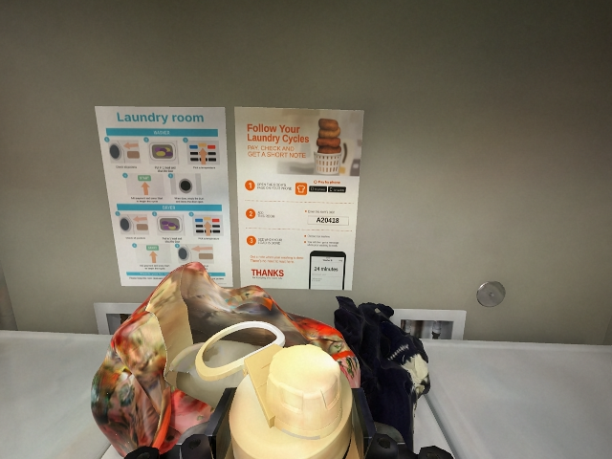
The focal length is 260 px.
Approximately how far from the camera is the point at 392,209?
34.71 inches

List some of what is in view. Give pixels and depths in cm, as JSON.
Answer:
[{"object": "yellow water bottle", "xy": [214, 376], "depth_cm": 17.8}]

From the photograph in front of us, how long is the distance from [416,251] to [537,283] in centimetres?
46.4

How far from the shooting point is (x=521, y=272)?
0.931m

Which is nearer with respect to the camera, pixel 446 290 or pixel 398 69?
pixel 398 69

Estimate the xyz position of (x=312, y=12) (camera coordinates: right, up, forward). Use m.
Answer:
(0.018, 0.625, 0.753)

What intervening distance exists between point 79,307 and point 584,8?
6.207 feet

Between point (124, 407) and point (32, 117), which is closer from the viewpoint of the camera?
point (124, 407)

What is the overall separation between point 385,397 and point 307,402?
1.577 ft

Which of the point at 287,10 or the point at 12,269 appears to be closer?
the point at 287,10

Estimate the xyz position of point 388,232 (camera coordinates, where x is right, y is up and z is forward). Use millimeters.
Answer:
(285, -12, 900)

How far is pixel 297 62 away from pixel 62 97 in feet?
2.402

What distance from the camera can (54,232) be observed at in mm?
902

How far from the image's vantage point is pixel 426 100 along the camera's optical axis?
805 mm

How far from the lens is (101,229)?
0.900 metres

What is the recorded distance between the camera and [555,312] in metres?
0.966

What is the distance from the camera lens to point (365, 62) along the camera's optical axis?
30.77 inches

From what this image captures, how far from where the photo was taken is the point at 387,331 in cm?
68.7
